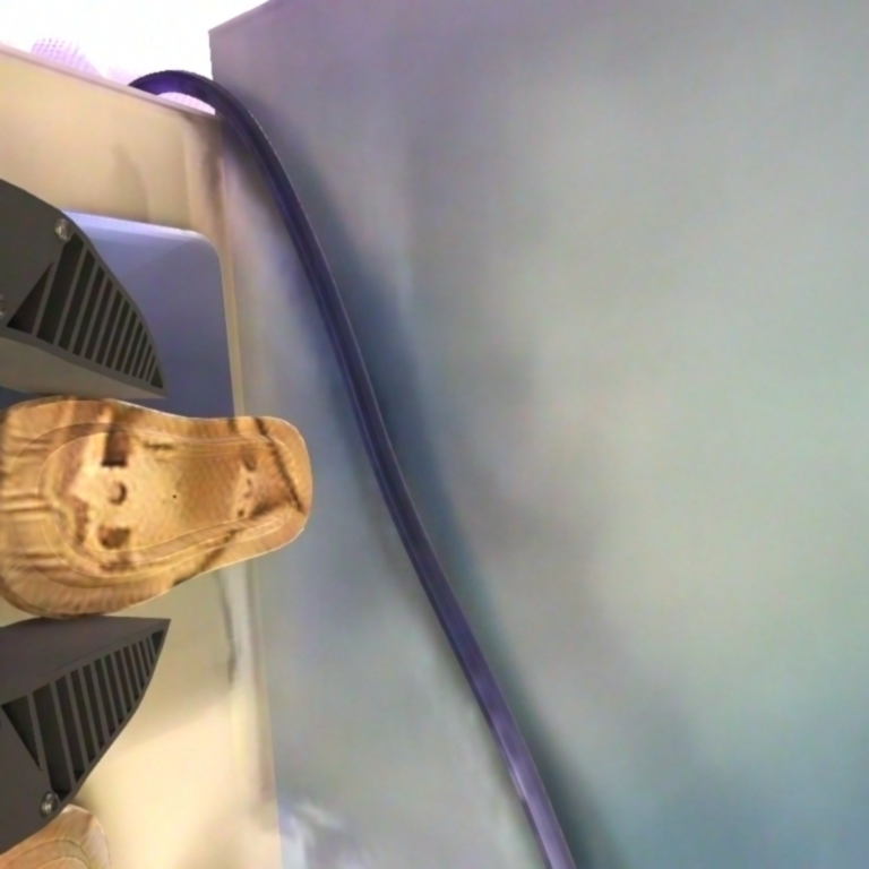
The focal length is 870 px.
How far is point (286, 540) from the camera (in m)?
0.216
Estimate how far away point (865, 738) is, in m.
0.190
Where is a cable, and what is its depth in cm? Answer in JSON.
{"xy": [340, 340], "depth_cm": 25.0}
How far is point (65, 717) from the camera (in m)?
0.141
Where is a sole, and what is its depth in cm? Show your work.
Pixel: (113, 474)
Edge pixels: (156, 409), (156, 597)
Apparent size = 597 - 409 = 188 px
Physical size ≈ 4.0 cm
Distance from the camera = focal length · physical size / apparent size = 870 · 4.0 / 188 = 18.5 cm
